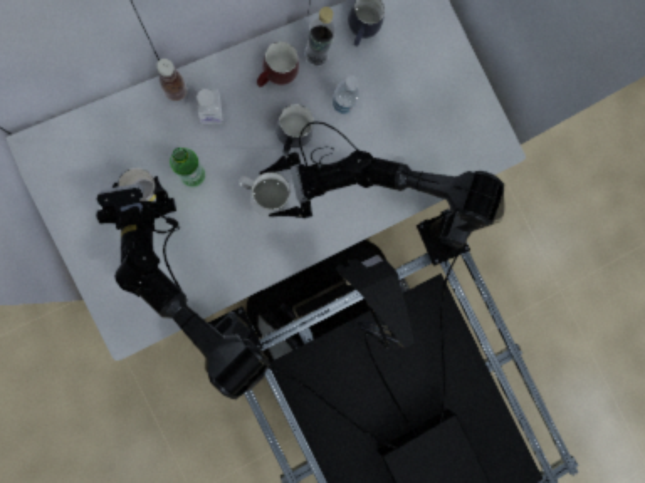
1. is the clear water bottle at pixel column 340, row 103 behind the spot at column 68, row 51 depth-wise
yes
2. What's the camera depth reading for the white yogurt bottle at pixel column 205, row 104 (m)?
1.34 meters
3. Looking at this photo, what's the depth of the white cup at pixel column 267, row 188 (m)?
1.31 meters
